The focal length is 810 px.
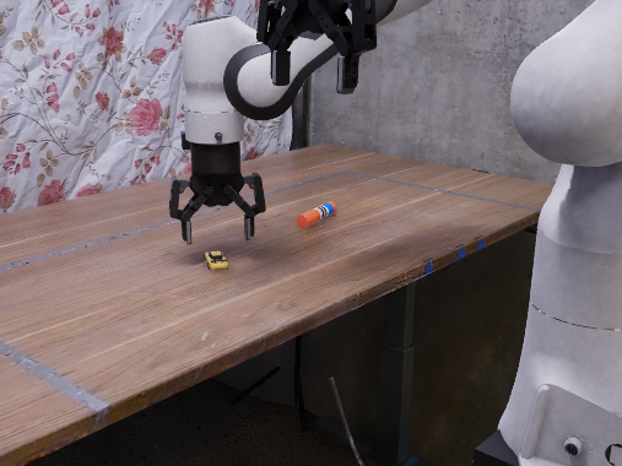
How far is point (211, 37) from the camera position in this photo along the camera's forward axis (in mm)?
1130

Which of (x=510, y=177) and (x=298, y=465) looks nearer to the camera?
(x=510, y=177)

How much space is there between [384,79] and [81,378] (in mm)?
1351

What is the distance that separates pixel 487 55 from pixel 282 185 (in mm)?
563

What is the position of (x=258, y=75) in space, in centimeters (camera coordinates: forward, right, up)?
(105.1, -6.9, 20.5)

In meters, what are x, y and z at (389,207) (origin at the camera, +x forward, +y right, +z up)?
(1.607, 0.156, 0.050)

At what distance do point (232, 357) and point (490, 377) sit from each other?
3.984ft

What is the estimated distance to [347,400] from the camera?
2392 millimetres

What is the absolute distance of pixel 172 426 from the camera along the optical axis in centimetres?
241.3

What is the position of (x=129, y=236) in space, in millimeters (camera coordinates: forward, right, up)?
(1405, -318, -5)

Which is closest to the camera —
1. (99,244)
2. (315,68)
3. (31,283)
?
(315,68)

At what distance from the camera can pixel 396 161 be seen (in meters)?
2.018

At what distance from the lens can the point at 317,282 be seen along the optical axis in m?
1.206

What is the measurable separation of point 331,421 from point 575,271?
1.808 m

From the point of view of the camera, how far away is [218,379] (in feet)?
8.823

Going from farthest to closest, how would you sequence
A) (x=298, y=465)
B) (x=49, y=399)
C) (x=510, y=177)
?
(x=298, y=465) > (x=510, y=177) > (x=49, y=399)

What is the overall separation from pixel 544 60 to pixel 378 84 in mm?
1508

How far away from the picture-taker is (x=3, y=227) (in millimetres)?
1439

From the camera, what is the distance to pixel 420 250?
135.6 centimetres

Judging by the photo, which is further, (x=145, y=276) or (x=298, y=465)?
(x=298, y=465)

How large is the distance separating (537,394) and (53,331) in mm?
617

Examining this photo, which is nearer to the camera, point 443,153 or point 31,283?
point 31,283

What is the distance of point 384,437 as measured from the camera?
2.195 m
